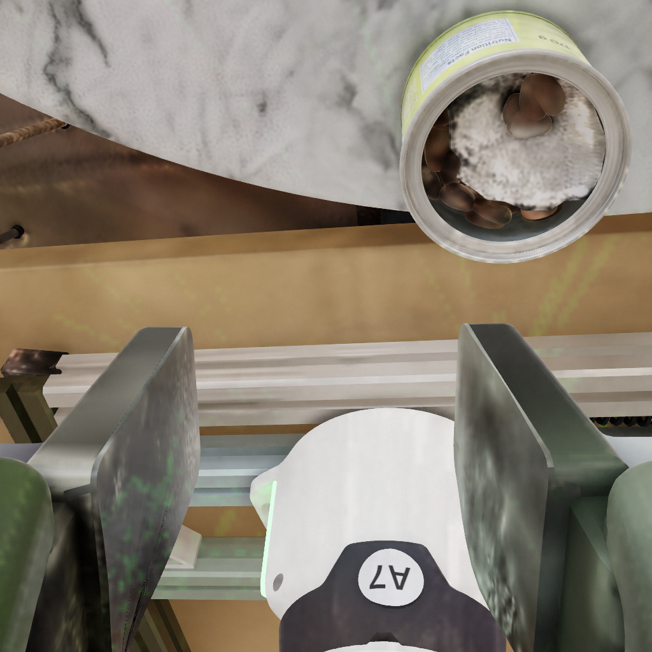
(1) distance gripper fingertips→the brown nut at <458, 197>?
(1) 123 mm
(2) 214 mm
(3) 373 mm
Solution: (2)
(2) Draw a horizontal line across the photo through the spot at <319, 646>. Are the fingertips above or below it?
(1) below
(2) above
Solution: (2)
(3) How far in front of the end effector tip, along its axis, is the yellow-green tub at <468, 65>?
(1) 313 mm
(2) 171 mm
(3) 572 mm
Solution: (2)
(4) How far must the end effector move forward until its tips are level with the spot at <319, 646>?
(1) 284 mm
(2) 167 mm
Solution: (2)
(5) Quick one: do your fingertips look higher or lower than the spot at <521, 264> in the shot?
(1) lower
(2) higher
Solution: (1)
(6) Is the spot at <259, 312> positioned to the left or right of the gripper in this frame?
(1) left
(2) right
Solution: (1)
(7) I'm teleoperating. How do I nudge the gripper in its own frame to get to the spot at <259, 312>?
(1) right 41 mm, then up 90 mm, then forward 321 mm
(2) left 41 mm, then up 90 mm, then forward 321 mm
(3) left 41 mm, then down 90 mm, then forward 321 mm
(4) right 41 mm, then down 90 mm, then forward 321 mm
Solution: (3)
